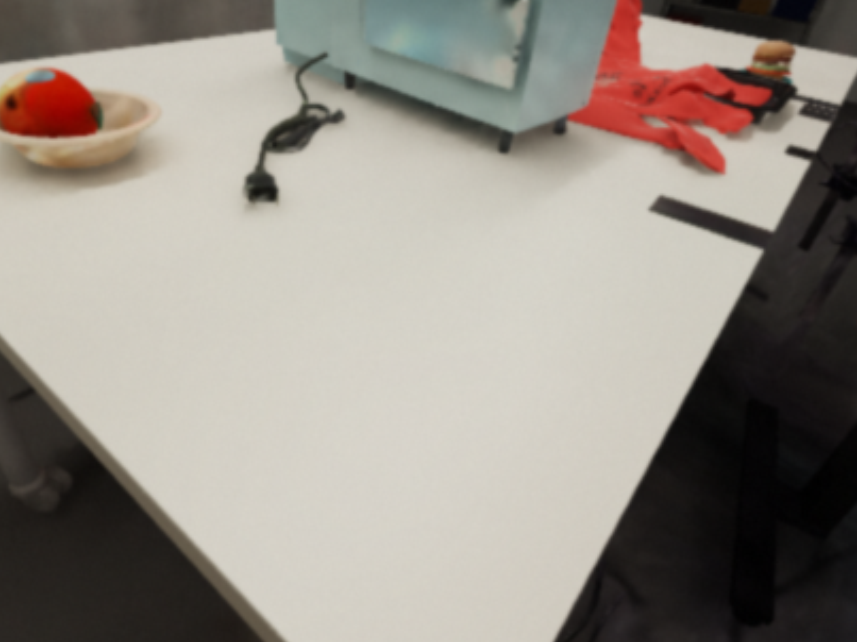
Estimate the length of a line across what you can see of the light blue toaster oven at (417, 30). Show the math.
Actual size ≈ 47.3 cm
Opposite edges: (274, 5), (599, 62)
Apparent size = sqrt((599 - 274)^2 + (62 - 5)^2) = 330 px
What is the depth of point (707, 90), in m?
0.85
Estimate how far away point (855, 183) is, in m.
0.94
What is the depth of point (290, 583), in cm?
23.6
